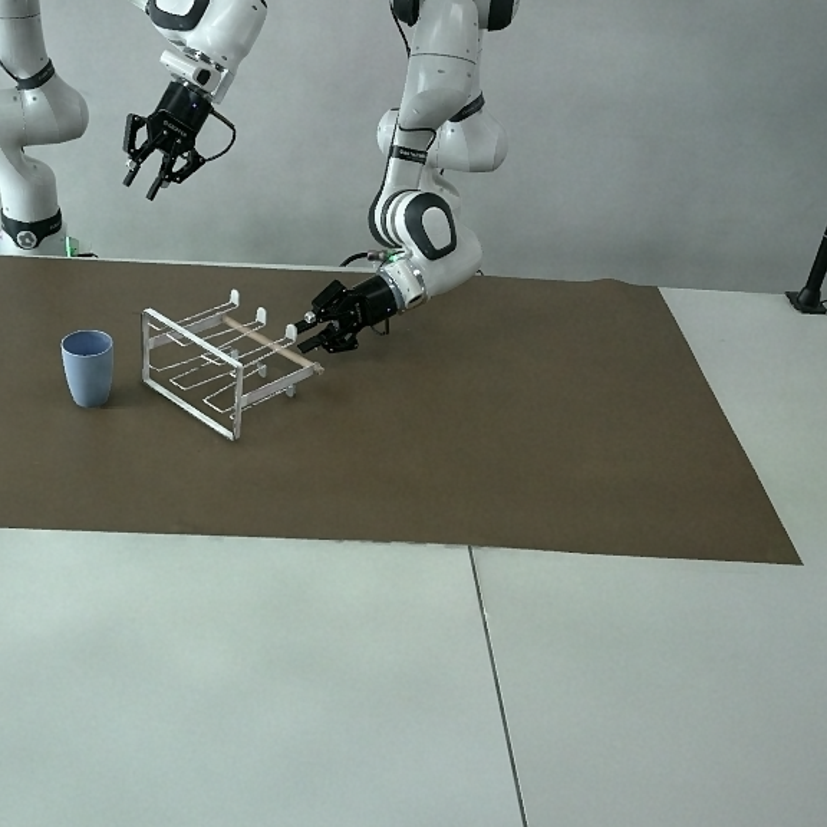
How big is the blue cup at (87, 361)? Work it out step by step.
Physical size ≈ 12.1 cm
Opposite edges: (87, 330), (87, 407)
Size in the image = 407 − 330 = 77 px
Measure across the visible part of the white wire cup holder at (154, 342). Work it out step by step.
Physical size ≈ 24.9 cm
Opposite edges: (148, 308), (278, 393)
Size in the image = √((278 − 148)² + (393 − 308)²) = 155 px
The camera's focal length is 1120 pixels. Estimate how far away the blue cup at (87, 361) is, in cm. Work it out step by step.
Distance = focal length × physical size ÷ size in the image = 1120 × 12.1 ÷ 77 = 176.0 cm
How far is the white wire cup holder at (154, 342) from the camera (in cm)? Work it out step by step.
Distance = focal length × physical size ÷ size in the image = 1120 × 24.9 ÷ 155 = 179.9 cm
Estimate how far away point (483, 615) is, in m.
1.45
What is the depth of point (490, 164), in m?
2.15
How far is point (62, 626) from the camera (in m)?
1.39
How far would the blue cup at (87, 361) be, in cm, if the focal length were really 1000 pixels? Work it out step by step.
Distance = focal length × physical size ÷ size in the image = 1000 × 12.1 ÷ 77 = 157.1 cm
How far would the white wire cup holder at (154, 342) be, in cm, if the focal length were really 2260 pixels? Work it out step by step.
Distance = focal length × physical size ÷ size in the image = 2260 × 24.9 ÷ 155 = 363.1 cm
